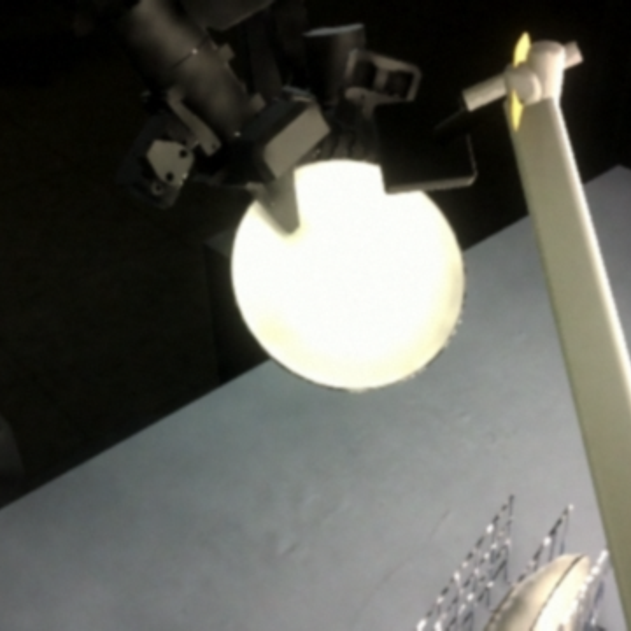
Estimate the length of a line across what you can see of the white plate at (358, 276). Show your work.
True size ≈ 18.0 cm
Edge pixels: (242, 216), (452, 336)
Size in the image = √((452 - 242)² + (336 - 216)²) = 242 px
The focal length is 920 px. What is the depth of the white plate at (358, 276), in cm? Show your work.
Distance = focal length × true size / size in the image = 920 × 18.0 / 242 = 68.4 cm
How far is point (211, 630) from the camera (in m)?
0.74
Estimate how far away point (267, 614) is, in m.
0.75
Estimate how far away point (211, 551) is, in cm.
80.7
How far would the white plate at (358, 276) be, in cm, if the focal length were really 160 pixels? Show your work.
Distance = focal length × true size / size in the image = 160 × 18.0 / 242 = 11.9 cm
